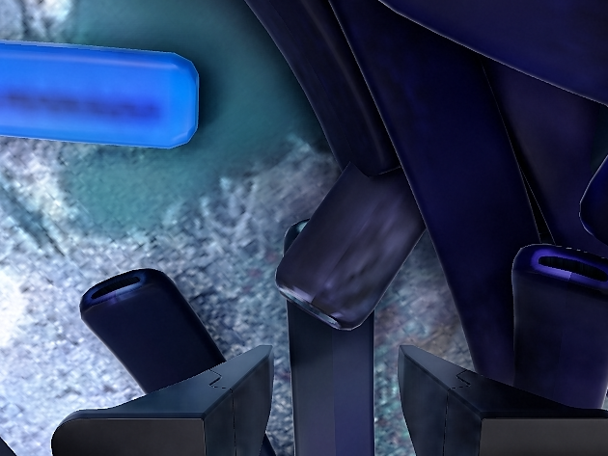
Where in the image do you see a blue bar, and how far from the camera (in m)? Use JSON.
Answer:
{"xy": [105, 79], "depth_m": 0.170}

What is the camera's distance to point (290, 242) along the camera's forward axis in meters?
0.178

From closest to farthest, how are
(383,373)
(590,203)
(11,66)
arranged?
(590,203), (11,66), (383,373)

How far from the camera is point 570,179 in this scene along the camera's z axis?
0.525 feet

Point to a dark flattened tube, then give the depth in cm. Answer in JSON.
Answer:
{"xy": [150, 342], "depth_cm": 18.9}

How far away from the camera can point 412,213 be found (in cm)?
16.6

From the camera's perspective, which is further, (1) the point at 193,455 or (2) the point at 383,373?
(2) the point at 383,373

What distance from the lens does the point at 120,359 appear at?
193 mm

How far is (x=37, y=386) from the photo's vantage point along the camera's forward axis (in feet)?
0.701

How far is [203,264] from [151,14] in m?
0.070

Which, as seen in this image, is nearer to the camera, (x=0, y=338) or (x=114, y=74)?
(x=114, y=74)

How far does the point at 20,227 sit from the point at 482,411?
5.36 inches

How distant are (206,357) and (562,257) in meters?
0.104

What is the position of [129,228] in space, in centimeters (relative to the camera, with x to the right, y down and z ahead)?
(-4.9, 0.0, 19.7)

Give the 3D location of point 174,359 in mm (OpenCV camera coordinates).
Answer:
(-37, 37, 195)

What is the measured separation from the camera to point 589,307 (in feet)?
0.465

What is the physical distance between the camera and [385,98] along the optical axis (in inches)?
5.96

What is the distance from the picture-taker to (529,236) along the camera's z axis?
165 mm

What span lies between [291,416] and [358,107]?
0.109 metres
